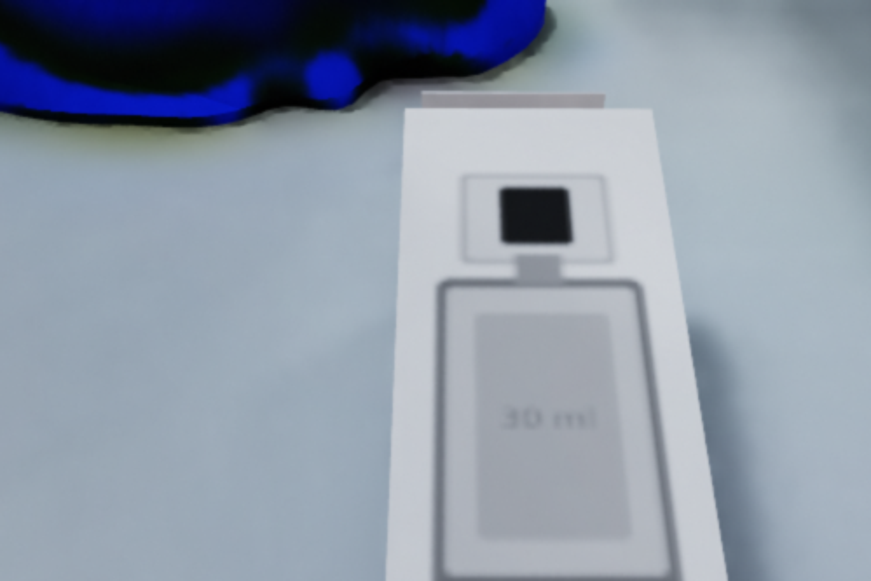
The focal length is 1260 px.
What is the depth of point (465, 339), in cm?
17.6
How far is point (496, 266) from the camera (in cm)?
18.6
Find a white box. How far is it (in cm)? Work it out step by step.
Position in the image: (498, 274)
Edges: (393, 393), (697, 393)
Size in the image = 697 − 393 = 304 px
Real size ≈ 4.1 cm
Depth = focal length × real size ÷ size in the image = 1260 × 4.1 ÷ 304 = 17.0 cm
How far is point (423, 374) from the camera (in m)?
0.172
